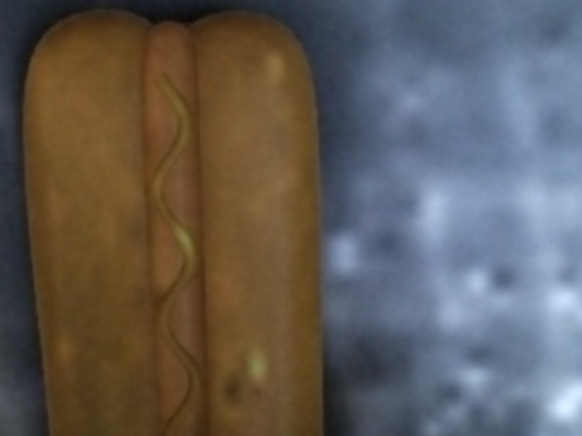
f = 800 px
Pixel (310, 410) — depth in millimetres? Reply in plain English. Estimated at 144 millimeters.
Which of pixel (200, 96) or pixel (440, 50) is the shorter distance from the camera? Reply in plain English. Should be pixel (200, 96).
How far does pixel (504, 22) lie from the point of view of this shot in millimetres? Reply in plain English. Roughly 150 millimeters.
Now find how far pixel (504, 22) is from pixel (565, 346). (in millimetres) Reply in plain English. Close to 66 millimeters.
